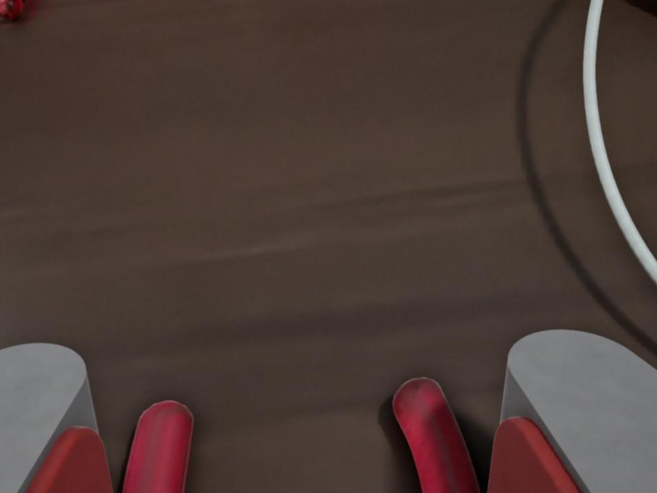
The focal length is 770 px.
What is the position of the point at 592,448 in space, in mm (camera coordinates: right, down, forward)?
(32, 25, 97)

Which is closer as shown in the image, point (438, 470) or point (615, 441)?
point (615, 441)

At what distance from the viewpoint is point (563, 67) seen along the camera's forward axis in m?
0.199

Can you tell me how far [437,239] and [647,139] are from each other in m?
0.059

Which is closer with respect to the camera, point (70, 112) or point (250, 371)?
point (250, 371)

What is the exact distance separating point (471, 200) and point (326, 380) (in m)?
0.055

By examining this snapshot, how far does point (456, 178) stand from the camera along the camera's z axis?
6.98 inches

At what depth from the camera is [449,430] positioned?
13.2 cm

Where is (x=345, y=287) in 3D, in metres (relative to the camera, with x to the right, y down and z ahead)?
(0.004, 0.009, 0.160)

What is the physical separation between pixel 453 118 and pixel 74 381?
11.6 centimetres

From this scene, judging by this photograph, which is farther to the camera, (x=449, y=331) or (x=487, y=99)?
(x=487, y=99)

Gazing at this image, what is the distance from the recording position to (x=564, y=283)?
6.35 inches

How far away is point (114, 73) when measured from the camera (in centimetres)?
19.7

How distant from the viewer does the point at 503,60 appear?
200 millimetres

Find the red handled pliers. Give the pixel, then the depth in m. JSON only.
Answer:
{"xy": [439, 437], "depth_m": 0.131}

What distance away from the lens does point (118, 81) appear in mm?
196

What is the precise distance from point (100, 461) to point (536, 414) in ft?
0.200

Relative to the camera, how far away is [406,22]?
0.686 feet
